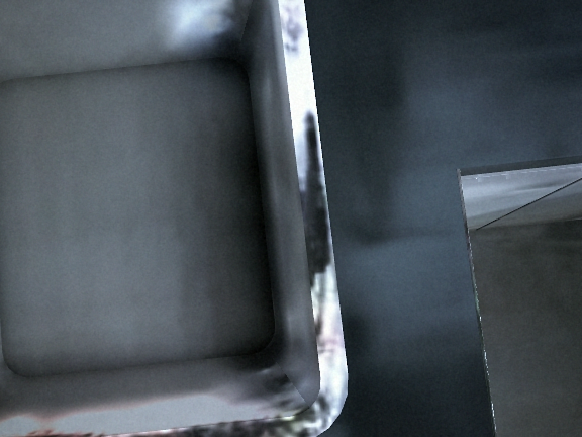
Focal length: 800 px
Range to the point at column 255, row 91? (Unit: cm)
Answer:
approximately 58.0 centimetres
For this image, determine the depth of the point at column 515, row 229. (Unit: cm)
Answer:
approximately 151.2 centimetres
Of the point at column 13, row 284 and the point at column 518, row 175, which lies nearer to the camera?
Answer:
the point at column 13, row 284
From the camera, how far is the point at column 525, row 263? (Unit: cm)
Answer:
approximately 150.4 centimetres
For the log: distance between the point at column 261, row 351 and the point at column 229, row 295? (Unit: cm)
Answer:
approximately 4.6 centimetres
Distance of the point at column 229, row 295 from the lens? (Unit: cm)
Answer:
approximately 57.6 centimetres
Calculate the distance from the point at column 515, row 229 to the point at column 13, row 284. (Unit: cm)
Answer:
approximately 112.4 centimetres
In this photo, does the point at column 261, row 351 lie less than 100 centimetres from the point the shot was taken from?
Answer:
yep
